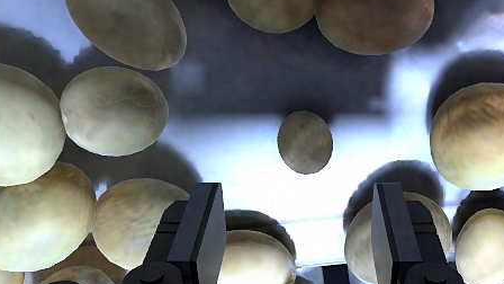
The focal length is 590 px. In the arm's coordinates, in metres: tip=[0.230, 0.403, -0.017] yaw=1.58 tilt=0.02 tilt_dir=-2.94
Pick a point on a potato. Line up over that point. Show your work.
Potato: at (300, 131)
Going straight down, the gripper lands at: (301, 146)
Gap right in the picture ≈ 0.000 m
Gap up in the picture ≈ 0.005 m
Picture right, in the arm's axes = (cos(yaw), sin(yaw)) = (cos(1.58), sin(1.58)) = (-0.009, 1.000)
Picture up, in the arm's axes = (-sin(yaw), cos(yaw)) = (-1.000, -0.009)
Move = gap right × picture right + gap up × picture up = 0.000 × (-0.009, 1.000) + 0.005 × (-1.000, -0.009) = (-0.005, 0.000) m
Target = tip + move = (0.230, 0.403) + (-0.005, 0.000) = (0.225, 0.403) m
Distance to move = √((-0.005)² + 0.000²) = 0.005 m
Lined up before the move (within 0.02 m)? 0.005 < 0.02, so yes
